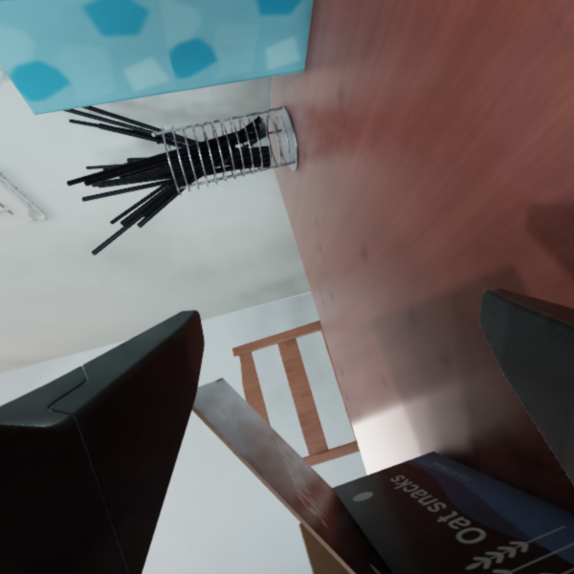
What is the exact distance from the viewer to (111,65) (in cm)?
36.3

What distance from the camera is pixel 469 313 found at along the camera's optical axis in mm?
236

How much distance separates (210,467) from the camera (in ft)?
5.680

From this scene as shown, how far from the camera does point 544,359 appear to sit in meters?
0.082

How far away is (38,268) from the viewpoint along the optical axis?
983mm

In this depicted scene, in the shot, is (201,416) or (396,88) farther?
(396,88)

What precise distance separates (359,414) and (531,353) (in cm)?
51.8

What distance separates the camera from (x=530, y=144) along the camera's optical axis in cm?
16.0

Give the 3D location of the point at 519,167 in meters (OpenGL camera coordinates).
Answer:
(0.097, 0.049, -0.169)

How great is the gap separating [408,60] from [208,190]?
0.669 metres

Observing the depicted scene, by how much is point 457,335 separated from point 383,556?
12.7cm

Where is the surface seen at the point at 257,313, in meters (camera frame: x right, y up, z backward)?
(-0.131, -0.119, -1.939)

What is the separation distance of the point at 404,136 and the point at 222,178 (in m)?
0.330

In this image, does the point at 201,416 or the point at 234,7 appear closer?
the point at 201,416

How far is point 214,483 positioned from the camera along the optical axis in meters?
1.714

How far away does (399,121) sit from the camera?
0.258 metres

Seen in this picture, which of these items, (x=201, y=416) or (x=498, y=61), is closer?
(x=201, y=416)
